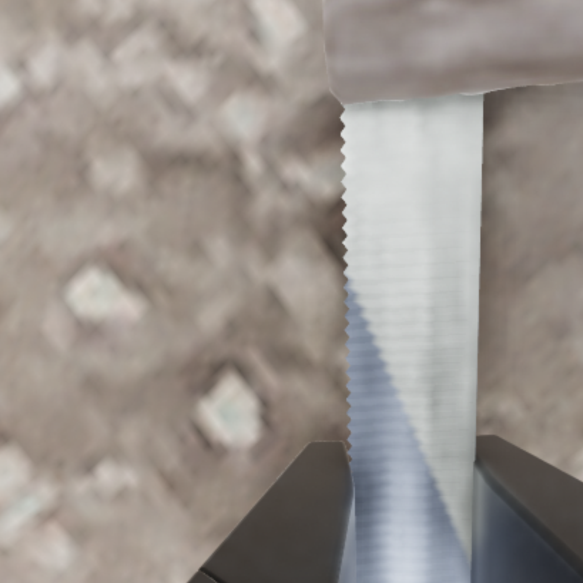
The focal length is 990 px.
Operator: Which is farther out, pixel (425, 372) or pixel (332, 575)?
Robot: pixel (425, 372)
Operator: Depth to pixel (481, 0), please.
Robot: ~80 mm
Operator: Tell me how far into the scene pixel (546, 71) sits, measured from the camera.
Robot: ~82 mm
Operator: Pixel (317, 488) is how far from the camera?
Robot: ~92 mm
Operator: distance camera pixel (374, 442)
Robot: ~98 mm
